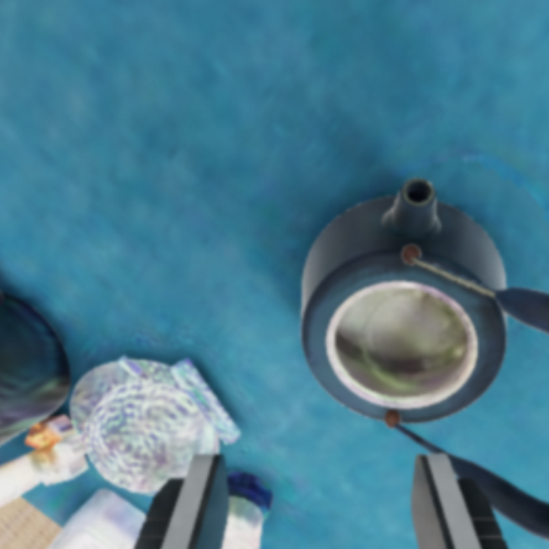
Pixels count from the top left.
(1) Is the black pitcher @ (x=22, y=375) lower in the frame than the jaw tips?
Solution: No.
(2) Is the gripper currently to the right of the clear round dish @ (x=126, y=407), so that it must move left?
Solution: yes
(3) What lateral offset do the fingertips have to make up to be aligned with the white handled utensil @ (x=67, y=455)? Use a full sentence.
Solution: Centering the tool tip on the white handled utensil calls for a sideways translation of 0.15 m to the left.
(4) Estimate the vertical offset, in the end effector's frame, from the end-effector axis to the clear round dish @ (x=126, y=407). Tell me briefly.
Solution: You'd move 0.08 m down.
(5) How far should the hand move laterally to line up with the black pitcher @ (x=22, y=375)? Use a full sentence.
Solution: The off-center distance of the black pitcher from the gripper centerline is 0.16 m to the left.
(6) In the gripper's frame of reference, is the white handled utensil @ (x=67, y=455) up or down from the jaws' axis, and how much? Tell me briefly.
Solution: Go 0.12 m down.
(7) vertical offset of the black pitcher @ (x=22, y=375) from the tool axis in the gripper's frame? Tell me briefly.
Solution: Go 0.06 m down.
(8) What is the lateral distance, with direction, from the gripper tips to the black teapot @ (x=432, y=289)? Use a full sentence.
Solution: To line the gripper up with the black teapot, it needs to move 0.04 m to the right.
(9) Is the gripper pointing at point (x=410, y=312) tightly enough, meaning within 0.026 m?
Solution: no
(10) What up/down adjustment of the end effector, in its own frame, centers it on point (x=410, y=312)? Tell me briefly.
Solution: Move 0.02 m down.
